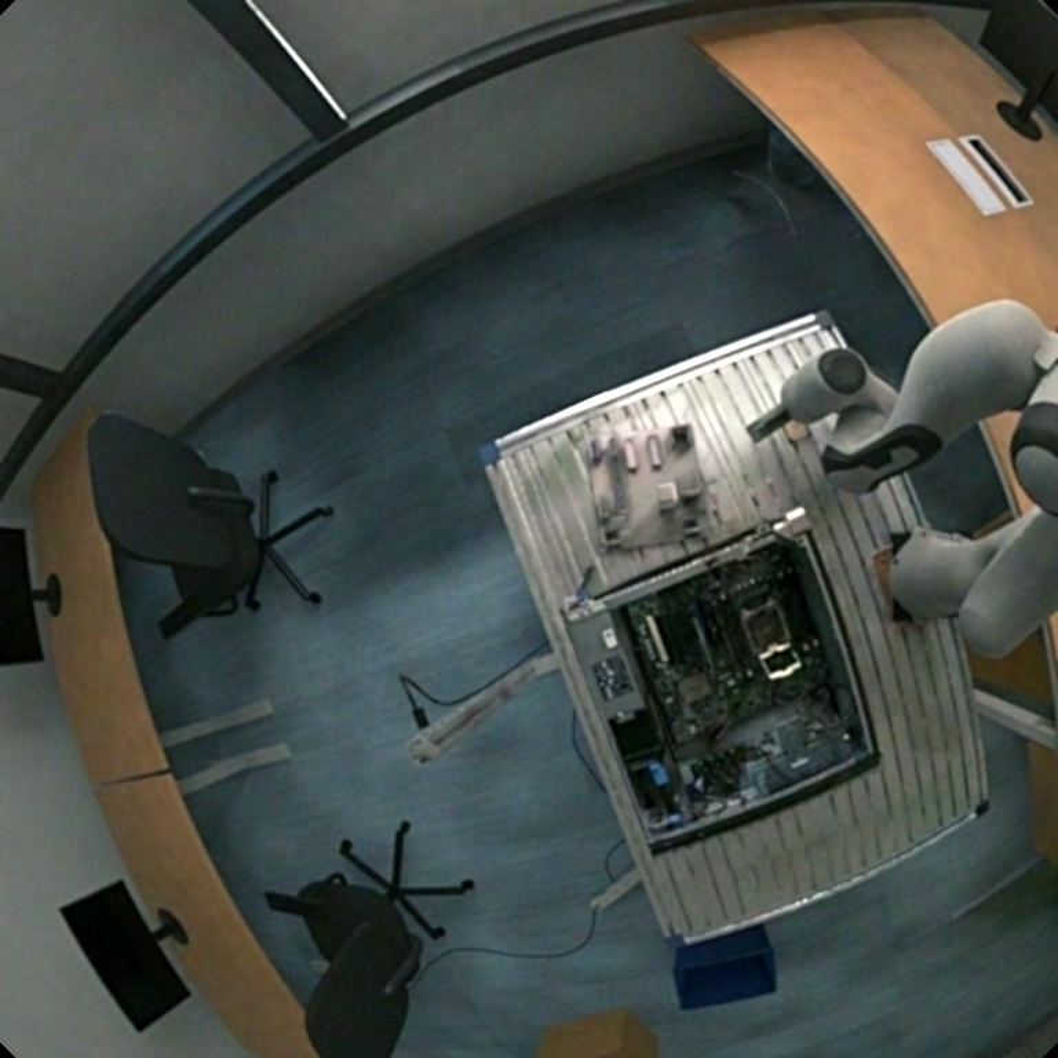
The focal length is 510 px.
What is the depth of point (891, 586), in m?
0.785
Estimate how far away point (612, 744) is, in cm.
74.9
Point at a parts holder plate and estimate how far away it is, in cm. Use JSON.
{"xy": [649, 453], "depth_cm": 93.6}
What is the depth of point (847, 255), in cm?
158.7
